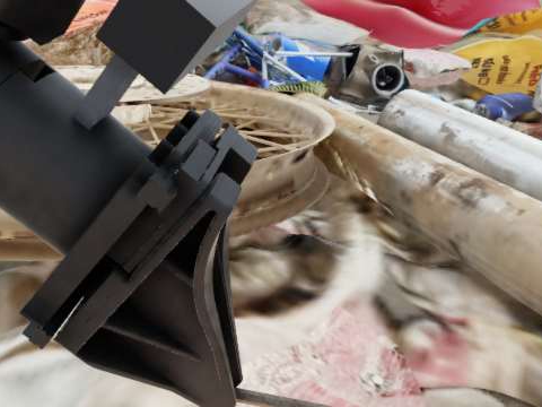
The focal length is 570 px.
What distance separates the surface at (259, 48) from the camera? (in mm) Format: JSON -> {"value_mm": 1002}
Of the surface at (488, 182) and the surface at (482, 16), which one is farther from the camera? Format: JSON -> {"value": "surface at (482, 16)"}
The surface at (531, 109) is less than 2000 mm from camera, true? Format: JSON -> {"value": true}
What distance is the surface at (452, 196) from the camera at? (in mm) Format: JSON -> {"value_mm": 522}
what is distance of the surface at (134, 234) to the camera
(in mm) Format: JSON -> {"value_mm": 207}
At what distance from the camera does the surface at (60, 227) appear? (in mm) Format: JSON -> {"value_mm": 210}
